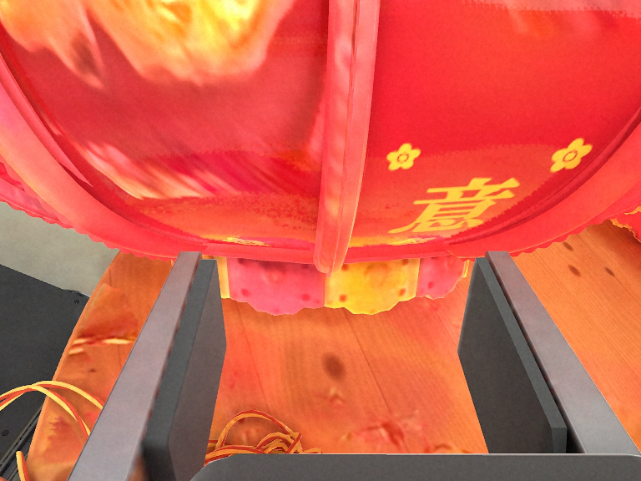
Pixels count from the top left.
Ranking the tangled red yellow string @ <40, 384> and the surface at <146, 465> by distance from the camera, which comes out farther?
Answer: the tangled red yellow string @ <40, 384>
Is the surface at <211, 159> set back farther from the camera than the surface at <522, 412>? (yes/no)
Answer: yes
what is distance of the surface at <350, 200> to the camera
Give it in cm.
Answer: around 20.0 centimeters
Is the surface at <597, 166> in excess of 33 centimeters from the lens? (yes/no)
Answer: no
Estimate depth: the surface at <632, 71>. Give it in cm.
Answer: around 21.0 centimeters
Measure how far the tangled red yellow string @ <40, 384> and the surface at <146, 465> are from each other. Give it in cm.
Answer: around 37.7 centimeters
